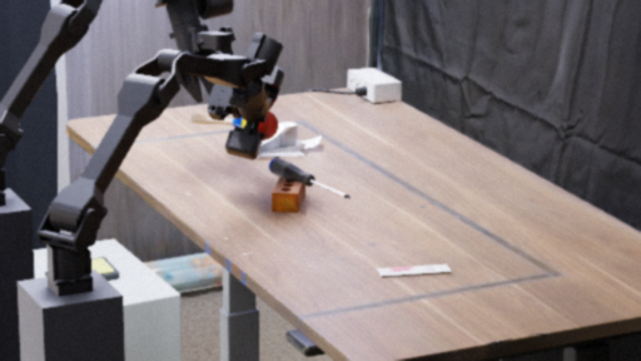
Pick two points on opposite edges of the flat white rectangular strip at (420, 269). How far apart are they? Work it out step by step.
Actual size ≈ 12.6 cm
Endpoints: (378, 273), (449, 268)
Size in the image = √((449 - 378)² + (273 - 268)²) = 71 px
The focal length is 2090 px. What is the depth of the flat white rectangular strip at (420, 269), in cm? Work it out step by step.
Distance from the camera = focal length · actual size / size in the image = 2090 · 12.6 / 71 = 370.9 cm
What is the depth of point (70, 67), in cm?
572.8
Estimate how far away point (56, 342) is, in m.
3.465
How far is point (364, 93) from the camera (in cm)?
463.1
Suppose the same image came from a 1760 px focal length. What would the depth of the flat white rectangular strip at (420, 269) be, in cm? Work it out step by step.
Distance from the camera = focal length · actual size / size in the image = 1760 · 12.6 / 71 = 312.3 cm
